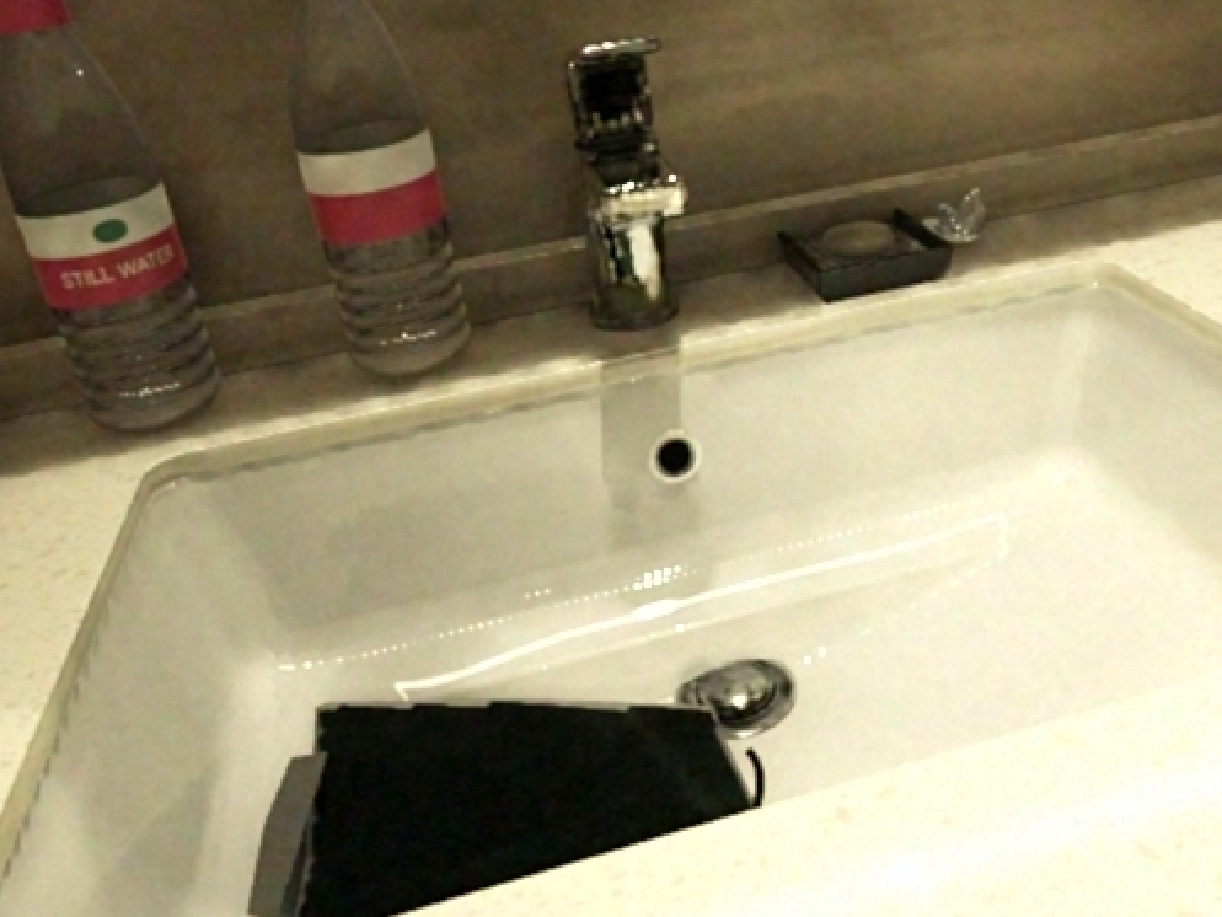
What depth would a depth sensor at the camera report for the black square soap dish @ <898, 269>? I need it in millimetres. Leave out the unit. 624
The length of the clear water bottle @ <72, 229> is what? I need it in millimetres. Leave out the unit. 193
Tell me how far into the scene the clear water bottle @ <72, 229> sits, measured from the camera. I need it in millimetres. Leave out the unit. 522
